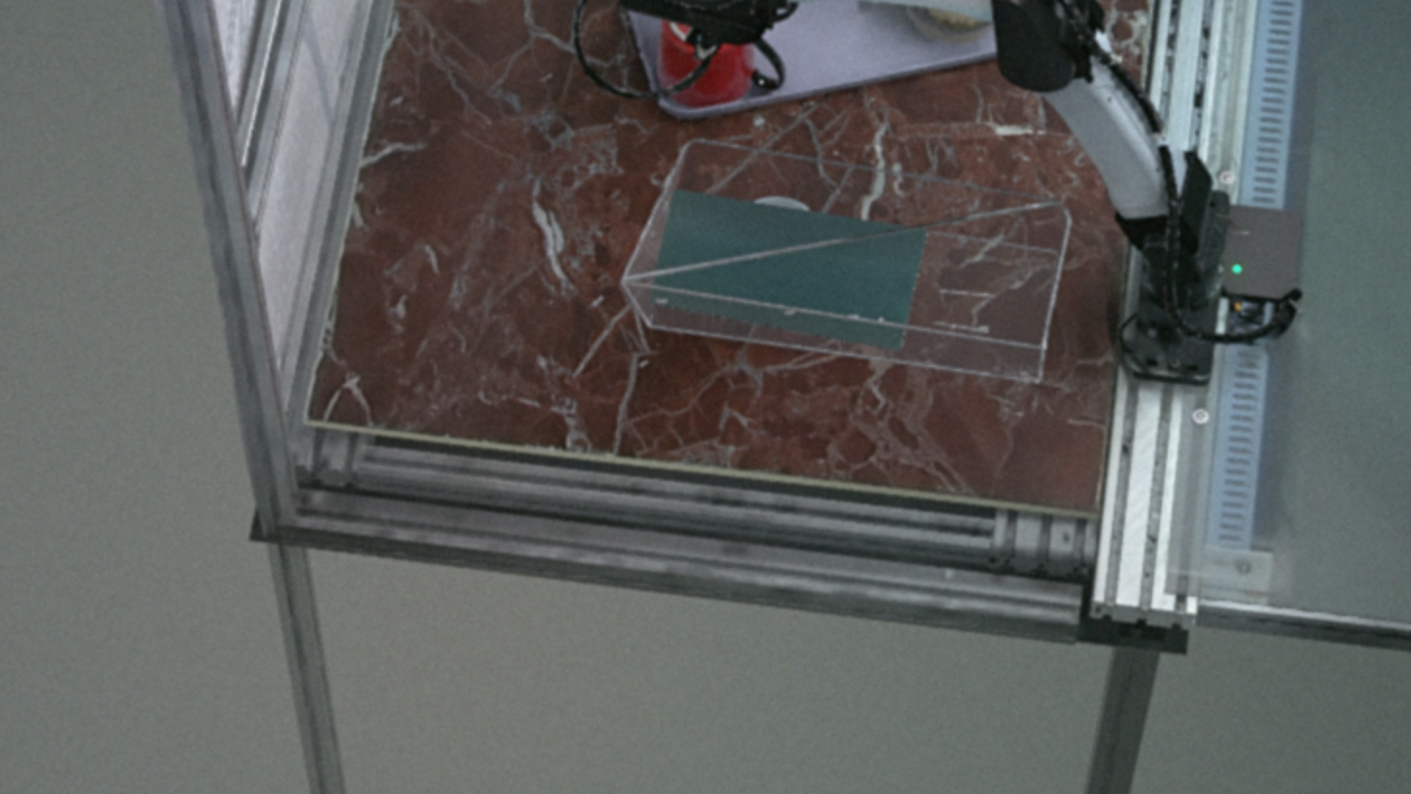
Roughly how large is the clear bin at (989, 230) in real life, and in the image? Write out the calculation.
Real size ≈ 33.4 cm
Edges: (645, 228), (1055, 296)
Apparent size = √((1055 - 645)² + (296 - 228)²) = 416 px
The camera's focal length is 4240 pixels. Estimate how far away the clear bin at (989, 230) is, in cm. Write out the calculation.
Distance from the camera = focal length × real size / apparent size = 4240 × 33.4 / 416 = 340.4 cm
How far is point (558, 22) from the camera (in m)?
3.971
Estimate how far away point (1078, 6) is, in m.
3.485
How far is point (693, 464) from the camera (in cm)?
374.0
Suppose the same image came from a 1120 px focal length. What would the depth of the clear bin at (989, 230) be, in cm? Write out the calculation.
Distance from the camera = focal length × real size / apparent size = 1120 × 33.4 / 416 = 89.9 cm
